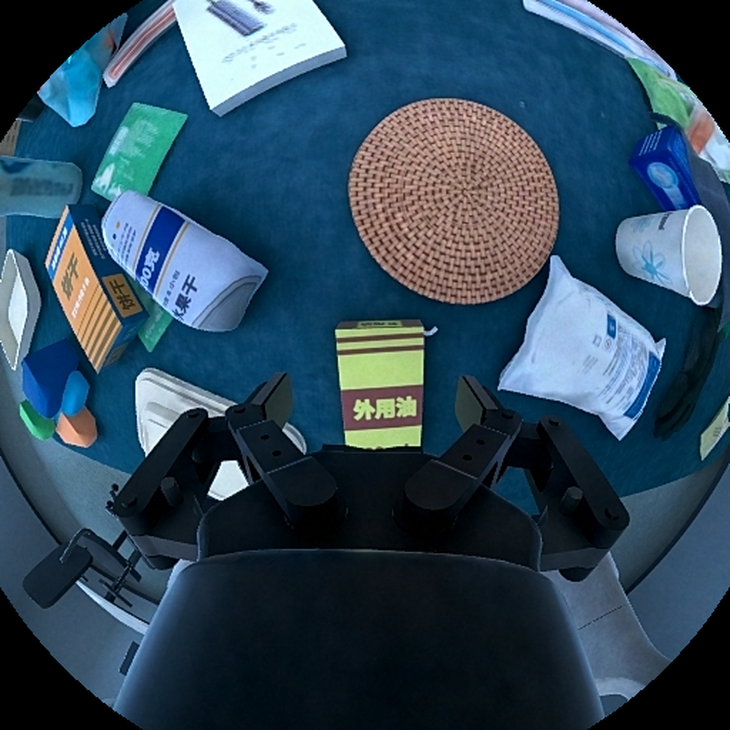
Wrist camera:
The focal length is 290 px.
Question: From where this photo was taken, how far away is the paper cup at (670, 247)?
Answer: It's roughly 10.9 centimeters from the lens.

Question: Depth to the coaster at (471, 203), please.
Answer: It's 17.1 centimeters away.

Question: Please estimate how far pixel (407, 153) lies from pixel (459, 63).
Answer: approx 10.5 centimeters

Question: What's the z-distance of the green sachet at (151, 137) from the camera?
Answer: Its depth is about 15.2 centimeters.

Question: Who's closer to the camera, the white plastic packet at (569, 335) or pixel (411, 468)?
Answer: Pixel (411, 468) sits closer.

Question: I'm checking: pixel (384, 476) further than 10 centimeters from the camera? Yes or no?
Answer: no

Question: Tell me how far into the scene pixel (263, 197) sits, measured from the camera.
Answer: That's 18.2 centimeters.

